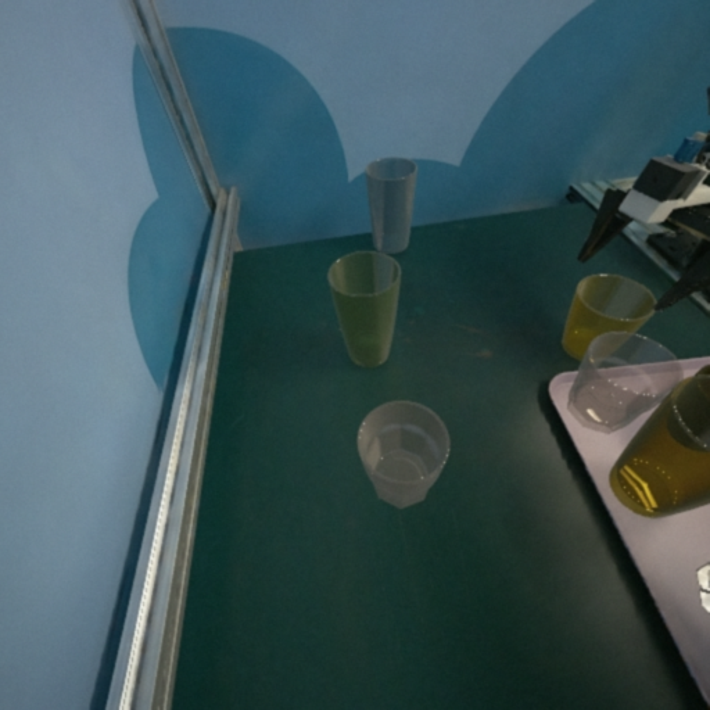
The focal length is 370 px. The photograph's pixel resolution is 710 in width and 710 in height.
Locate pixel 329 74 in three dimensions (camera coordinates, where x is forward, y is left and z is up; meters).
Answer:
(0.581, 0.040, 0.442)

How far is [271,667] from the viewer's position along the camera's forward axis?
0.310 m

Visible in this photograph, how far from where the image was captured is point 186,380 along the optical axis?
0.398 m

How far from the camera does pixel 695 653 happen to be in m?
0.294

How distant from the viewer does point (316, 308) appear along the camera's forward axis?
594 mm

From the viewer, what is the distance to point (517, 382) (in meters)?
0.476

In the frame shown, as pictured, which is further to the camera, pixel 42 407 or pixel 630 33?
pixel 630 33

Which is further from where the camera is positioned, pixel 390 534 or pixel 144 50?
pixel 144 50

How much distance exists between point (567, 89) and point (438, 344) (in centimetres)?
52.8

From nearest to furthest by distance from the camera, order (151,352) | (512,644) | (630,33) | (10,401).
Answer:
1. (10,401)
2. (512,644)
3. (151,352)
4. (630,33)

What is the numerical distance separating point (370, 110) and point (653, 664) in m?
0.772

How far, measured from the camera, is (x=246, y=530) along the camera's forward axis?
15.05 inches

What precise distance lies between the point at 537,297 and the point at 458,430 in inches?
10.90

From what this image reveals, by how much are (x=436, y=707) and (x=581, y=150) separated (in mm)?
903

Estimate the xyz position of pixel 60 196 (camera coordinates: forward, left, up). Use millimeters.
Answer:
(305, 244, 131)

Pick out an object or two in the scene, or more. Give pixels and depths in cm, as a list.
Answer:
- tall pale blue glass (388, 226): 62.7 cm
- clear glass (608, 404): 37.5 cm
- tall green glass (373, 316): 41.9 cm

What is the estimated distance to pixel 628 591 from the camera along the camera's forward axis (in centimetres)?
32.6

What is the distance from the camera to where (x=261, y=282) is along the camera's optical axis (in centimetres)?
64.9
